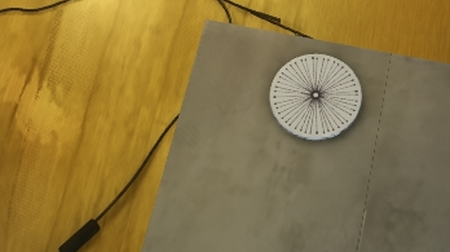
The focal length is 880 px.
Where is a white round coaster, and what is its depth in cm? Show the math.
Pixel: (330, 85)
Endpoints: (270, 96), (362, 96)
Span in the image = 362 - 270 = 92 px
Real span ≈ 10.4 cm
Distance = focal length * real span / span in the image = 880 * 10.4 / 92 = 99.5 cm
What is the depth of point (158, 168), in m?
1.751
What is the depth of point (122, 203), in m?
1.719
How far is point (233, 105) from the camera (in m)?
0.998
